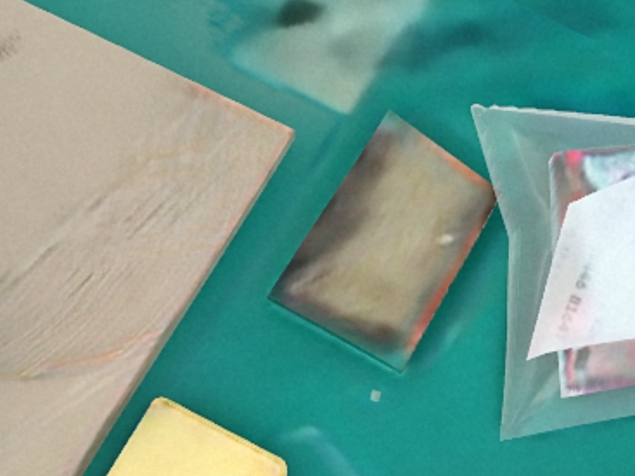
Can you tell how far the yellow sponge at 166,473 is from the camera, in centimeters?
The distance from the camera to the yellow sponge at 166,473 is 45.6 centimeters.
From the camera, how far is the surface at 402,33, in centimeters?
The distance between the lens and the surface at 402,33 is 51.9 centimeters.
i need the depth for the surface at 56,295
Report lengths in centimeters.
The surface at 56,295 is at a depth of 47.6 centimeters.
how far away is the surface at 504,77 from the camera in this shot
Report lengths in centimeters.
In camera coordinates, the surface at 504,77 has a depth of 51.3 centimeters.
